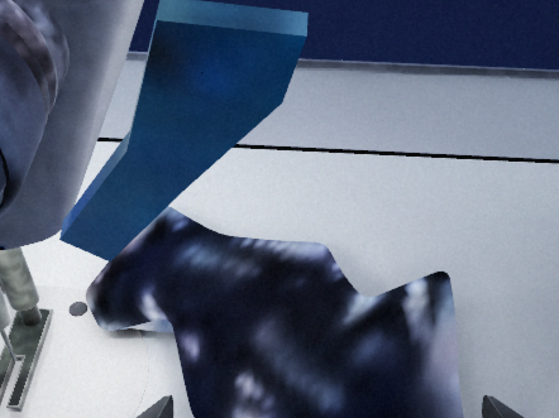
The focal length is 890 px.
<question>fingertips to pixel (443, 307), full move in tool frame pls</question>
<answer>Right 3 centimetres, up 2 centimetres and forward 1 centimetre</answer>
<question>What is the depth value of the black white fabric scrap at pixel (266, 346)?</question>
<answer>20 centimetres</answer>
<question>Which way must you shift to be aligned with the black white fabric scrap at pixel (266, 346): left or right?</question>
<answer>Left</answer>
